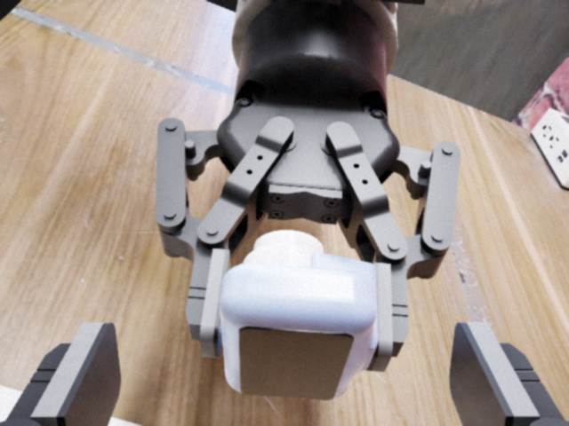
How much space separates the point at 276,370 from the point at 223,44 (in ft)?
1.868

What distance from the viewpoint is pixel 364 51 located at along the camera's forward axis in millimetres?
287

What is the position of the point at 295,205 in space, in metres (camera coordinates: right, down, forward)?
(0.005, -0.003, 0.271)

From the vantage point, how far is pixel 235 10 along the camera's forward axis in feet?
6.465

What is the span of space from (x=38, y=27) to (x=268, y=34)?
39.3 centimetres

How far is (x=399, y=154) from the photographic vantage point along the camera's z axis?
28.5 centimetres

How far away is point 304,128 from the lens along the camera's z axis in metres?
0.283

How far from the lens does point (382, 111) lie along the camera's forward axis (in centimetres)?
29.6

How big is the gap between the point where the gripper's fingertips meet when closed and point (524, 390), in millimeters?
61

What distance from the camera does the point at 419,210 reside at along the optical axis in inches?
11.08

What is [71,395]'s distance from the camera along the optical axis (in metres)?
0.126

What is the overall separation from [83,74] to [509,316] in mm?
434

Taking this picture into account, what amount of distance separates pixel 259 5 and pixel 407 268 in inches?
5.99

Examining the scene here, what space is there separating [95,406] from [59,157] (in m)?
0.360

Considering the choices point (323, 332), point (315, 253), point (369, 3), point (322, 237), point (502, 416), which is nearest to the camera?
point (502, 416)

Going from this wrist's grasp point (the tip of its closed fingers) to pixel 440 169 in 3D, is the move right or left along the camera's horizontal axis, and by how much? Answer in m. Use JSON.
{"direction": "right", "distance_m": 0.068}

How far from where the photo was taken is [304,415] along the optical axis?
37.4 centimetres

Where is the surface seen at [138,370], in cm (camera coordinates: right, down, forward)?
(-8.3, 9.0, 35.4)

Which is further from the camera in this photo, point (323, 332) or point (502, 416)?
point (323, 332)

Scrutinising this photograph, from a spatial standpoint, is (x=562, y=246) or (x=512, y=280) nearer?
(x=512, y=280)

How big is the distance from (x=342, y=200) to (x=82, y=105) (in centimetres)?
33.9

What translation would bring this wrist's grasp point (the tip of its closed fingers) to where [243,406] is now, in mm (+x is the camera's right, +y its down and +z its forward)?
(-24, 80, 198)

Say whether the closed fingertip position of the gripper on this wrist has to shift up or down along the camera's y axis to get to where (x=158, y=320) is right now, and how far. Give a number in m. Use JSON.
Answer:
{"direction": "down", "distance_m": 0.033}

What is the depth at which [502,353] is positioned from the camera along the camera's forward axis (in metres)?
0.140

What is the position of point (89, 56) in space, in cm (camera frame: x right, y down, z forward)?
(-18.6, -15.0, 59.3)

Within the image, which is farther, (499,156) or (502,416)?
(499,156)

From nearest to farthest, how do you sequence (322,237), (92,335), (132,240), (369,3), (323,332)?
(92,335), (323,332), (369,3), (132,240), (322,237)
